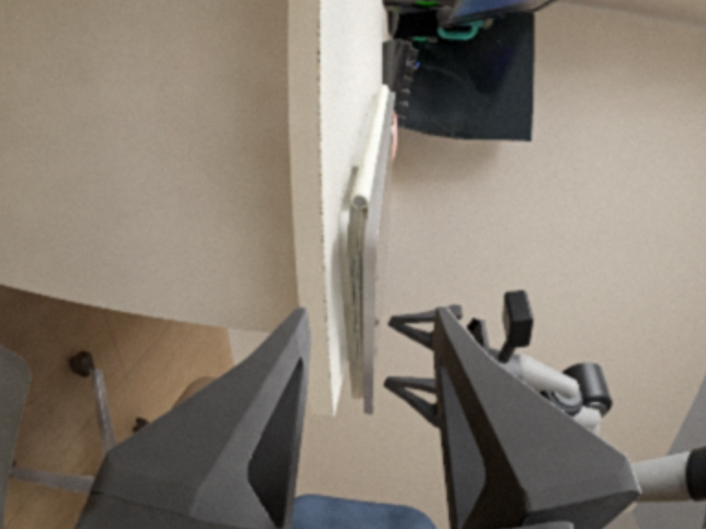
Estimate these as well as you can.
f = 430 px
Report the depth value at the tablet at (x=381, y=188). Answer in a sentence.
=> The camera sees the tablet at (x=381, y=188) at a depth of 24.9 cm.
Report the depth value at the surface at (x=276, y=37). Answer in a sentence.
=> The camera sees the surface at (x=276, y=37) at a depth of 19.9 cm.
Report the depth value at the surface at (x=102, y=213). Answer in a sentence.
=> The camera sees the surface at (x=102, y=213) at a depth of 26.0 cm.
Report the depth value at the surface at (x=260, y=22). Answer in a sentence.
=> The camera sees the surface at (x=260, y=22) at a depth of 19.7 cm.
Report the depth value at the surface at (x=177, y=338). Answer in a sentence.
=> The camera sees the surface at (x=177, y=338) at a depth of 150.5 cm.
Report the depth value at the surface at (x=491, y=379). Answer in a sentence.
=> The camera sees the surface at (x=491, y=379) at a depth of 8.1 cm.
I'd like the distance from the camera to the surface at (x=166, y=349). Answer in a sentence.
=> Measured from the camera, the surface at (x=166, y=349) is 142.4 cm away.
